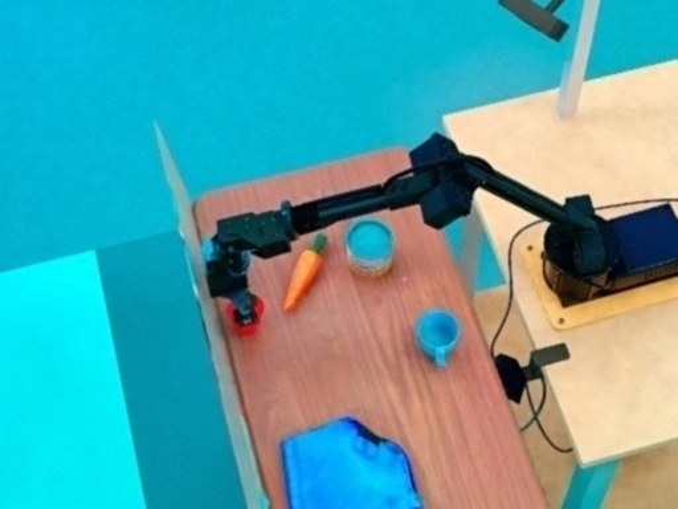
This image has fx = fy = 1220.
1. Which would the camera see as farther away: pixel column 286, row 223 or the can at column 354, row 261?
The can at column 354, row 261
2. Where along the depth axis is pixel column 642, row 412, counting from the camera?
1.58 metres
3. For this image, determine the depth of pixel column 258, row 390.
1.61 metres
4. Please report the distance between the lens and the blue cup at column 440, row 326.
1.64 metres
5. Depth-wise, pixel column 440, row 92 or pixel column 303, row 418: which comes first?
Pixel column 303, row 418
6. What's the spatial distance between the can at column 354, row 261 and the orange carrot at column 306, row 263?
0.07 metres
